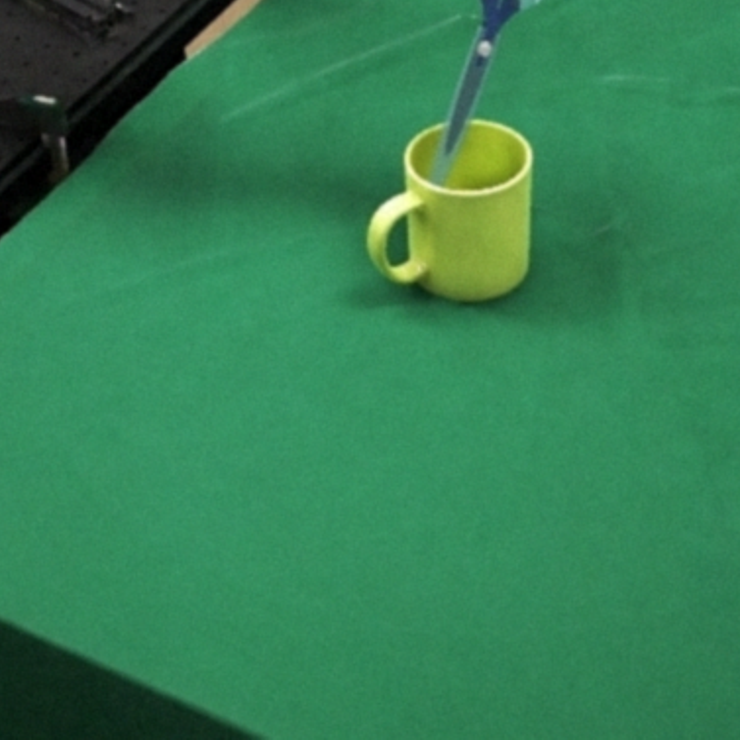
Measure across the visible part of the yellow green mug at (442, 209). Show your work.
Actual size ~ 10.2 cm
Edge pixels: (381, 207), (529, 212)
Size in pixels = sqrt((529 - 381)**2 + (212 - 207)**2) = 148 px
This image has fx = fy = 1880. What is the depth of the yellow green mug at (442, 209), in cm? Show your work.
Distance = focal length * actual size / size in pixels = 1880 * 10.2 / 148 = 129.6 cm
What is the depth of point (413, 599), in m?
1.087
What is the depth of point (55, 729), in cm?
113.5
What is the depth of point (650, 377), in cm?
121.0
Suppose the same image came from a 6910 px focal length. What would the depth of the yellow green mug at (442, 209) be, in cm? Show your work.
Distance = focal length * actual size / size in pixels = 6910 * 10.2 / 148 = 476.2 cm
